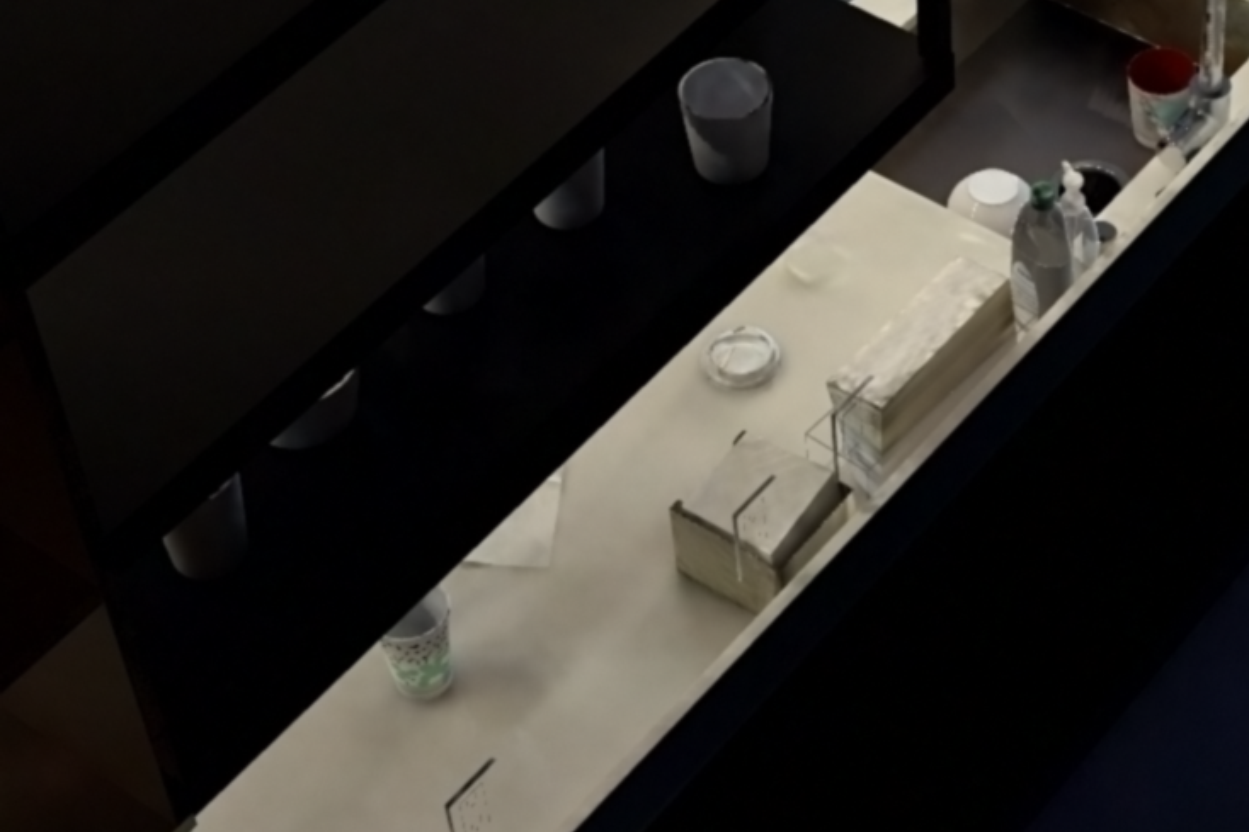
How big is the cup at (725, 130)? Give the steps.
True size ≈ 12.3 cm
Endpoints: (725, 57), (725, 185)
Size in pixels = 185 − 57 = 128 px
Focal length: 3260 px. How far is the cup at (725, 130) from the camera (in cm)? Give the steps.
Distance = focal length × true size / size in pixels = 3260 × 12.3 / 128 = 313.3 cm
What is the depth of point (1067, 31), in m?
4.536
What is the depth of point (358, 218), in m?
2.693
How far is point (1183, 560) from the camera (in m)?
4.517
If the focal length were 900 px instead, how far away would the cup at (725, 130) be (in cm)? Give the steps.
Distance = focal length × true size / size in pixels = 900 × 12.3 / 128 = 86.5 cm
